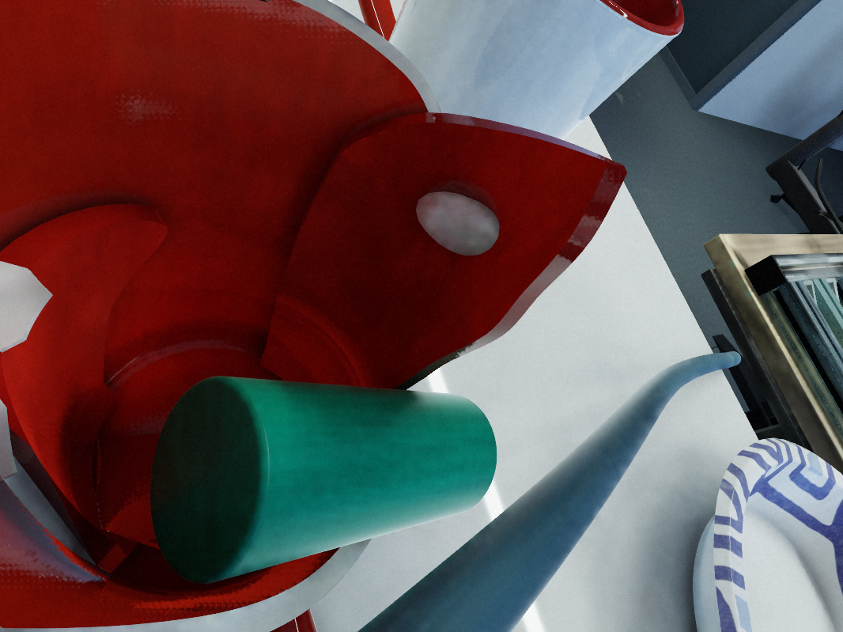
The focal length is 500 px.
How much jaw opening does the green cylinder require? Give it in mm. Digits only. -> 28
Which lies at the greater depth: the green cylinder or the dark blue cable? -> green cylinder
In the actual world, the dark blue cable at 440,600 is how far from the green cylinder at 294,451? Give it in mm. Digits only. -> 38
